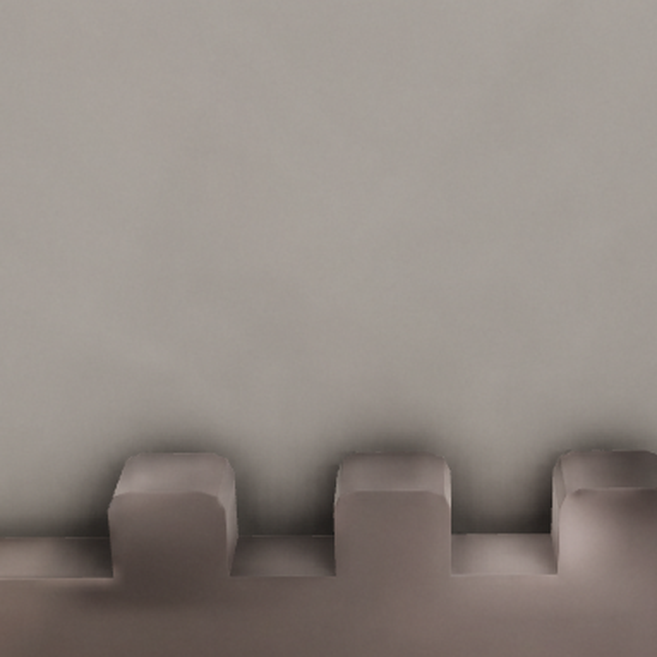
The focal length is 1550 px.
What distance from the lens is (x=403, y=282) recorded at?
0.093 m

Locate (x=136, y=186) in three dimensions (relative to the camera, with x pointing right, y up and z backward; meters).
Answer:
(-0.011, 0.008, -0.092)

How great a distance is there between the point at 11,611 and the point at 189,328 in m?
0.021

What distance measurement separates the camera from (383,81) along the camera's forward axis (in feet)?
0.290

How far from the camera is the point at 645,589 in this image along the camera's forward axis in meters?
0.095

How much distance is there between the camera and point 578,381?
0.312 ft

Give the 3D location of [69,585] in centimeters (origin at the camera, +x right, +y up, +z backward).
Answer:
(-1.6, -1.6, -9.7)

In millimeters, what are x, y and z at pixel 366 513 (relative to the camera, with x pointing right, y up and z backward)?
(2, -11, -93)

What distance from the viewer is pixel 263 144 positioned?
90mm

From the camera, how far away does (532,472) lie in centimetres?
9.8

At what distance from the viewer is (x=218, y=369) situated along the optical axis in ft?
0.316

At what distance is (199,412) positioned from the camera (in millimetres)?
98

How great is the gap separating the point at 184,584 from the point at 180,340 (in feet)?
0.049

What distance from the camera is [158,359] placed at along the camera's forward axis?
0.316 feet

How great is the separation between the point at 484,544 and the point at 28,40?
0.135 feet
